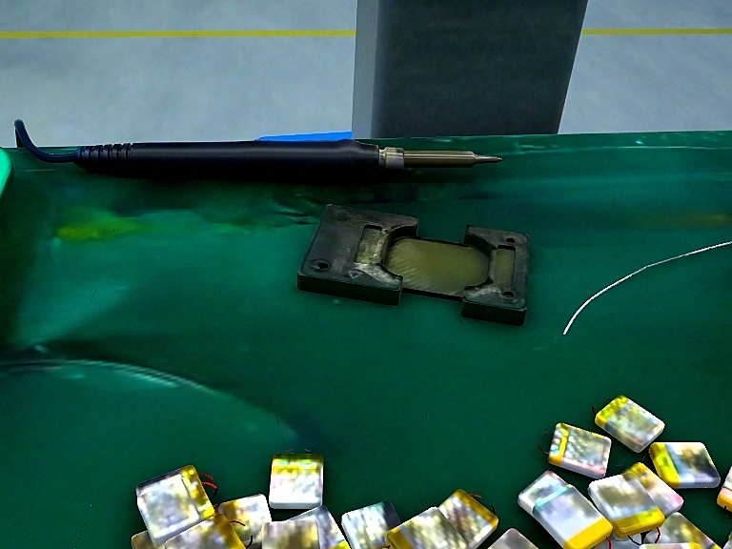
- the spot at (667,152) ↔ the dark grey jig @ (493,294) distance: 7.3 in
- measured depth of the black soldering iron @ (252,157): 14.8 in
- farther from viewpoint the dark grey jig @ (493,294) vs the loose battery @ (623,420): The dark grey jig
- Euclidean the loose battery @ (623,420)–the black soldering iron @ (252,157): 8.3 in
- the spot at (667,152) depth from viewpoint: 16.9 in
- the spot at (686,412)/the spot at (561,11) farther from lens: The spot at (561,11)
